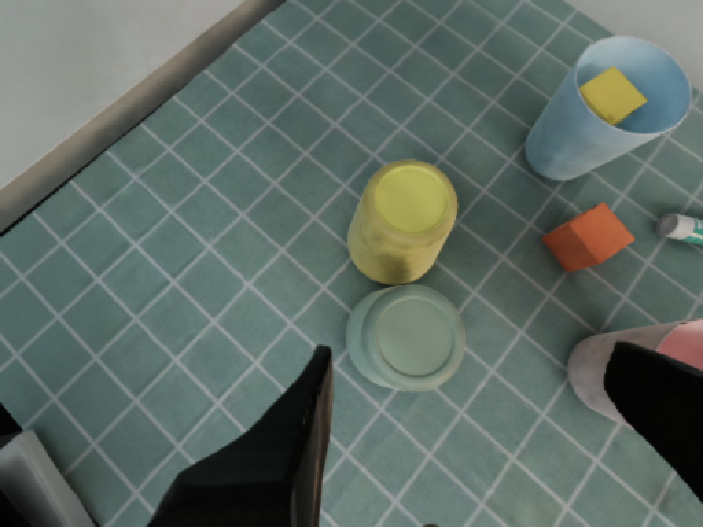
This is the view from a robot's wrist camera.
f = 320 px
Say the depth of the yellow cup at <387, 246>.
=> 0.193 m
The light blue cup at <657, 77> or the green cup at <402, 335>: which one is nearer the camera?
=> The green cup
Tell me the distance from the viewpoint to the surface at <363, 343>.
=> 0.174 m
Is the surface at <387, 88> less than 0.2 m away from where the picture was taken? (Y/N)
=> N
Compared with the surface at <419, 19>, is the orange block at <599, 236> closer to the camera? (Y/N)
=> Y
